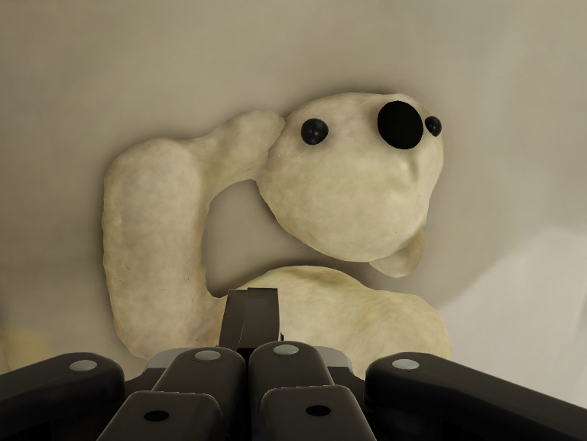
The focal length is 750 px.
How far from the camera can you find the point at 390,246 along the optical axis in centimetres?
22.1

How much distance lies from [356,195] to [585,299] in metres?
0.160

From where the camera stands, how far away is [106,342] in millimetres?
227

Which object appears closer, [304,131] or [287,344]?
[287,344]

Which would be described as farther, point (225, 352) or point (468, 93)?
point (468, 93)

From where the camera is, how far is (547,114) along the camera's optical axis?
264 millimetres

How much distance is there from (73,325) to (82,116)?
0.213ft

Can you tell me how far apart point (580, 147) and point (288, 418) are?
0.222 meters

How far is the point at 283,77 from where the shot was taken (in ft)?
0.696

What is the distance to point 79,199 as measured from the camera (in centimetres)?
20.0

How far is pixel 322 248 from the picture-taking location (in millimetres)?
223

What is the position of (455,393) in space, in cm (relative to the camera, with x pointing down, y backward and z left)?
(2.4, -10.5, -2.3)

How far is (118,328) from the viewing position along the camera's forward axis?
0.222 metres

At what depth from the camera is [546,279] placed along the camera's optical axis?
0.993ft

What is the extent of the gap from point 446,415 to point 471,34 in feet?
0.517

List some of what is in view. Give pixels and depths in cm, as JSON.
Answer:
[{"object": "cream plush bear", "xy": [366, 184], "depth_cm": 20.7}]

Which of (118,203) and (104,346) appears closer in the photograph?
(118,203)

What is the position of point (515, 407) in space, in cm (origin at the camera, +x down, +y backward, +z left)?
(2.5, -10.1, -2.9)
